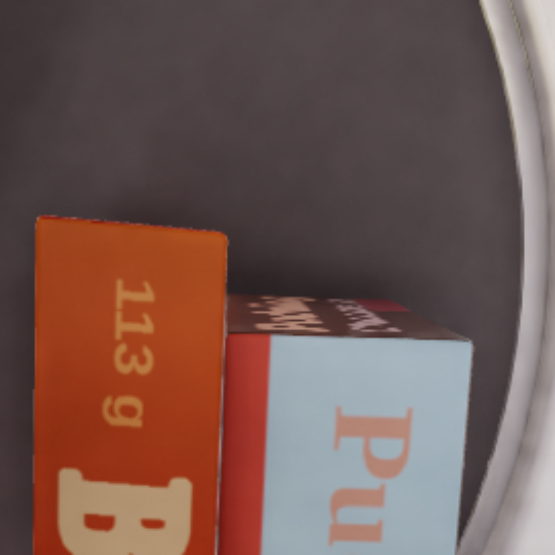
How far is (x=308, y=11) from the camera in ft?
0.49

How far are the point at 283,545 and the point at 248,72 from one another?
0.08 metres

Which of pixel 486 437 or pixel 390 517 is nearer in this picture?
pixel 390 517

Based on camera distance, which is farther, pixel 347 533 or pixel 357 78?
pixel 357 78

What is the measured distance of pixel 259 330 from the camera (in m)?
0.10

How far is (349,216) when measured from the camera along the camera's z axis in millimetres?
154

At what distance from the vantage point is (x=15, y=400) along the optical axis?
5.99 inches

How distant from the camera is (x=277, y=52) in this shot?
0.15m

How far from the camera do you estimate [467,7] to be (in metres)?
0.15

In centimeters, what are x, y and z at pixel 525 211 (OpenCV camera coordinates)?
(4.3, -1.1, 15.7)

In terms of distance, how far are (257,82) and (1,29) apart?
0.141 feet

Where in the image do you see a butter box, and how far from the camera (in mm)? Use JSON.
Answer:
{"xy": [132, 439], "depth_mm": 100}

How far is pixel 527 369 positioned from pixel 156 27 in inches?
3.42

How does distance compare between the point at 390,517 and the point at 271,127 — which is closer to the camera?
the point at 390,517

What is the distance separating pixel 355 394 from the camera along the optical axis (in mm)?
105

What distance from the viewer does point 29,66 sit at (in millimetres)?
148

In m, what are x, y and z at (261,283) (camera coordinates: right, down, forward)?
(-0.003, 0.001, 0.153)

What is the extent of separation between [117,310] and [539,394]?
0.09 meters
